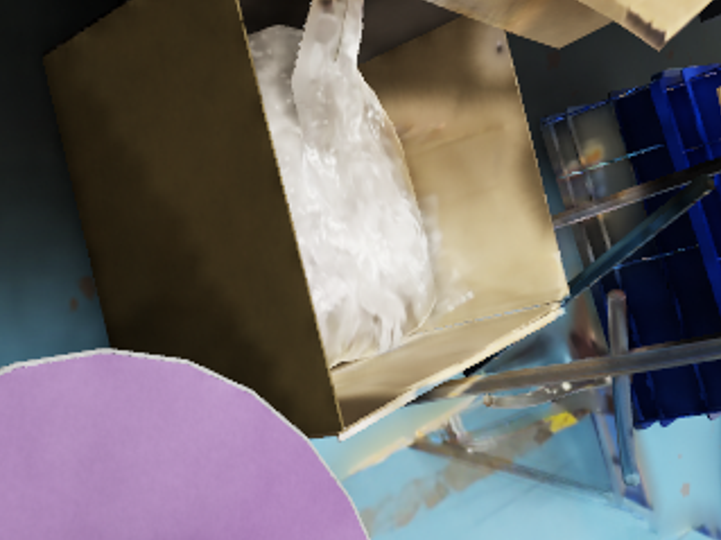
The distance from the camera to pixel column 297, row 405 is 987 mm.
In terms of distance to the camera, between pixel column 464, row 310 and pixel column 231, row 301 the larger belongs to pixel column 464, row 310.
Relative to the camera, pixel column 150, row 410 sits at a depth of 795 mm.
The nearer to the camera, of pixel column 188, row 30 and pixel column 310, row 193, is pixel column 188, row 30.
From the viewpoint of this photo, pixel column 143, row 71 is 1072 mm away.
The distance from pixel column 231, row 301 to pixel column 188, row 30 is 263 mm.
